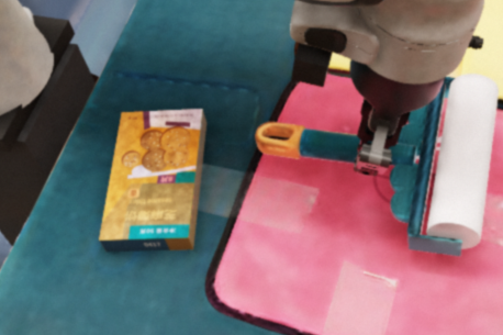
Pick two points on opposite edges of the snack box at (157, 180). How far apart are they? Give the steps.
True size ~ 8.9 cm
Opposite edges: (110, 176), (199, 185)
Size in the image = sqrt((199 - 110)**2 + (185 - 176)**2) = 89 px
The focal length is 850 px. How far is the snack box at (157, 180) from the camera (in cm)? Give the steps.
Depth = focal length * true size / size in the image = 850 * 8.9 / 89 = 85.0 cm
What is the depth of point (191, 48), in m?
0.95
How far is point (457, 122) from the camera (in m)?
0.75
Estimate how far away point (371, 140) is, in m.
0.72
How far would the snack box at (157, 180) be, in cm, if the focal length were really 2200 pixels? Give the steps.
Depth = focal length * true size / size in the image = 2200 * 8.9 / 89 = 220.0 cm
